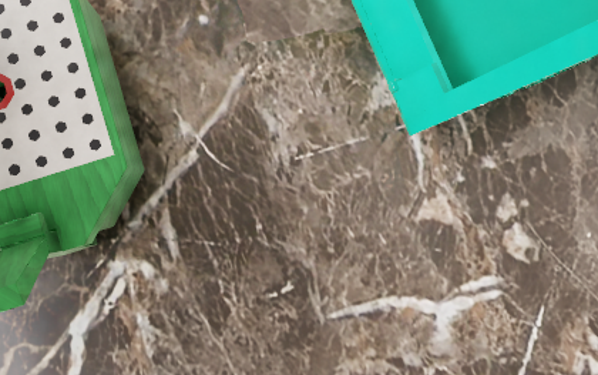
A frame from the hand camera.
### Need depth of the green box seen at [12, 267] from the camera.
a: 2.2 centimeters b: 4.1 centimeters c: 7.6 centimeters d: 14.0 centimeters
d

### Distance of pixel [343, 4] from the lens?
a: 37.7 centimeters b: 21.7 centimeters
b

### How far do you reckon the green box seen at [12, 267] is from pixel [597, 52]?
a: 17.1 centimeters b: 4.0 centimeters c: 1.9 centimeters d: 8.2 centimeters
a

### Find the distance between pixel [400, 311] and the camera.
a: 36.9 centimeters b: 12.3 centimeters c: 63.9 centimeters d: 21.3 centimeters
d

